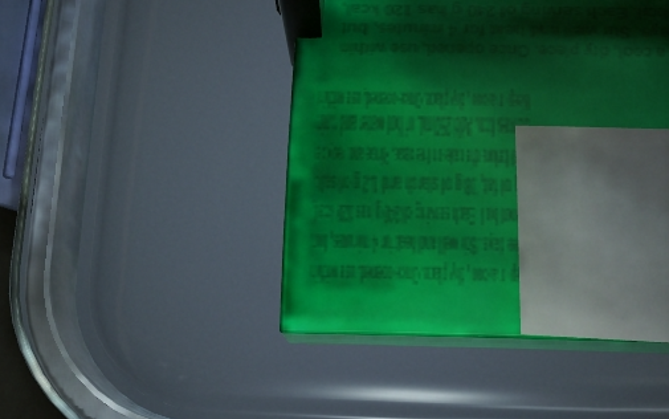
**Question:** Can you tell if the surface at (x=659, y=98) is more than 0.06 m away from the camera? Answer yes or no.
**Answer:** Yes

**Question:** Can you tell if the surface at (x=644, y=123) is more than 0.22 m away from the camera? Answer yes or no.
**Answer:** No

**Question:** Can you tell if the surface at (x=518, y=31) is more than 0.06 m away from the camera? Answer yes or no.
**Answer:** Yes

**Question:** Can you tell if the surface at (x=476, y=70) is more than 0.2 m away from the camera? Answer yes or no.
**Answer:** No

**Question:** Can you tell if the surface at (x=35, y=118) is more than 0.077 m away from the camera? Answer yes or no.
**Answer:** Yes

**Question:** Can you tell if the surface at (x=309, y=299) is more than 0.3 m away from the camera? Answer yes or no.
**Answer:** No

